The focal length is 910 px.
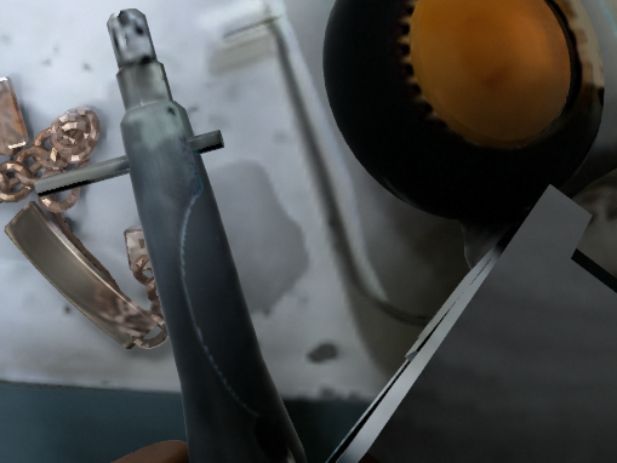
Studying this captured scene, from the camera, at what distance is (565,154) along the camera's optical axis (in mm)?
221

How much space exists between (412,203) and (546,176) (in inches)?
1.28

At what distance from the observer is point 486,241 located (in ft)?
0.735

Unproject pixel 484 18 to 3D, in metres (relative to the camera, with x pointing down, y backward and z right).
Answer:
(-0.049, -0.212, 0.041)

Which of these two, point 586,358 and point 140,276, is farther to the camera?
point 140,276

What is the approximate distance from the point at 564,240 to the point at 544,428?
0.036 m

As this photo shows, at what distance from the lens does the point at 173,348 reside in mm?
184

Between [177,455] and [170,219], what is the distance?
1.97 inches

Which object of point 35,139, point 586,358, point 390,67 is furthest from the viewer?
point 35,139

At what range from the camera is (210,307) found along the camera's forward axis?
179mm

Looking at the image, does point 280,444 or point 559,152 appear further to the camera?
point 559,152

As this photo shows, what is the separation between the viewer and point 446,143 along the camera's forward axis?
208 mm

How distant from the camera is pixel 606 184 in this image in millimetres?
226

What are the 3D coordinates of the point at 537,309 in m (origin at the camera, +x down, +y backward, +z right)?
(0.008, -0.088, 0.022)

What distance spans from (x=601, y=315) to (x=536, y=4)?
14.4cm

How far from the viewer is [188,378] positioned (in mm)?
181

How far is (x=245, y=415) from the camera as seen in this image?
178mm
